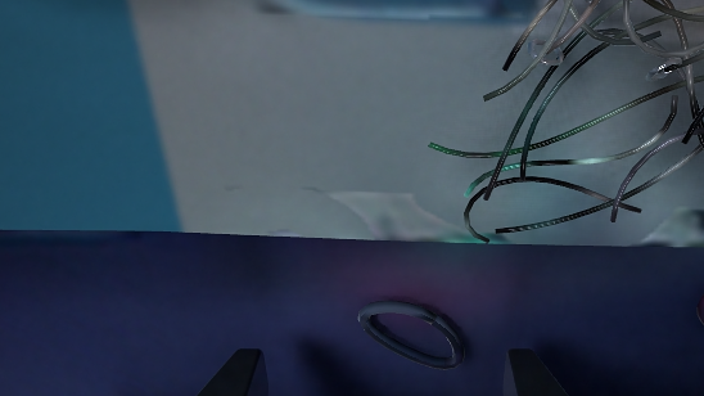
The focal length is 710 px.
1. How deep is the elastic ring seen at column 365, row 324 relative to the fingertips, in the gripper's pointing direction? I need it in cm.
Around 0.7 cm forward.
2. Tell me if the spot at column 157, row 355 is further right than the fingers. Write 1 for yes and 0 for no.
0
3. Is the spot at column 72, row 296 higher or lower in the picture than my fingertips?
The spot at column 72, row 296 is higher in the picture.
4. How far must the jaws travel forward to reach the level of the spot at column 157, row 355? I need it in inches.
Roughly 0.5 in ahead of the tips.
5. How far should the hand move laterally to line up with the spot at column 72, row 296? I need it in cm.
About 5.6 cm to the left.
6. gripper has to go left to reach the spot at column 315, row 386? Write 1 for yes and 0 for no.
1
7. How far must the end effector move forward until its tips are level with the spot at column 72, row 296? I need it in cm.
I'd say 1.1 cm.
